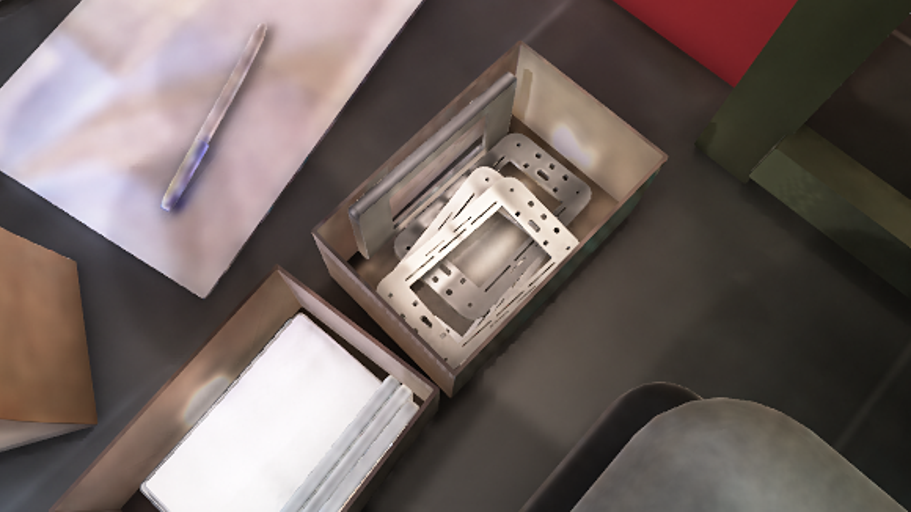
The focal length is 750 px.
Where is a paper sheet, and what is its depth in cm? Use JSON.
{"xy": [58, 124], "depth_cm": 49.3}
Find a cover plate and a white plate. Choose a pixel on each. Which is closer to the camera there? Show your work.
Cover plate: at (382, 228), depth ≈ 42.7 cm
White plate: at (354, 427), depth ≈ 34.4 cm
Depths: 34.4 < 42.7
Closer: white plate
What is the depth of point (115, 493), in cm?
38.1
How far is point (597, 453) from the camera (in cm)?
32.0
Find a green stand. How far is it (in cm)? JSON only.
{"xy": [801, 69], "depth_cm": 36.6}
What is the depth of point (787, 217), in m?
0.457
